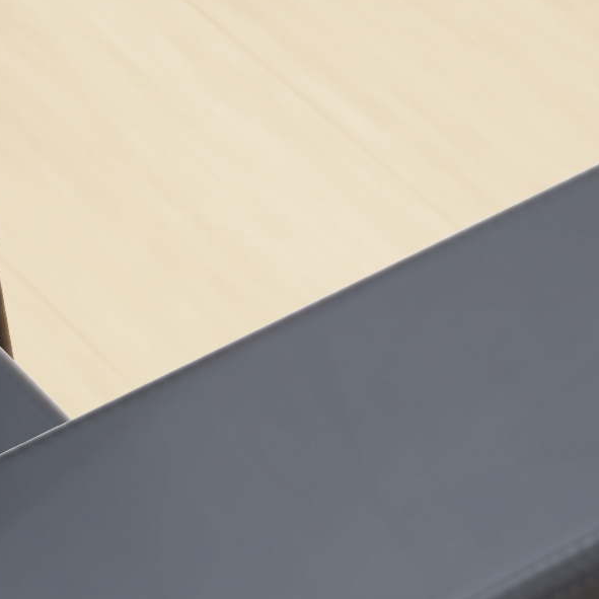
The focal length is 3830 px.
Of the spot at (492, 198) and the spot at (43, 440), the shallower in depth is the spot at (43, 440).
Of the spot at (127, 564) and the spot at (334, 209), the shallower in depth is the spot at (127, 564).
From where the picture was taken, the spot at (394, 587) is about 43.2 cm away.
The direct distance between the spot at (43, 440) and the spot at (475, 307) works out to 5.6 cm.
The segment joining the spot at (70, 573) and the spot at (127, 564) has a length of 0.7 cm.
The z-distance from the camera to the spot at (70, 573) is 43.8 cm.
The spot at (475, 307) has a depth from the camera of 46.9 cm.
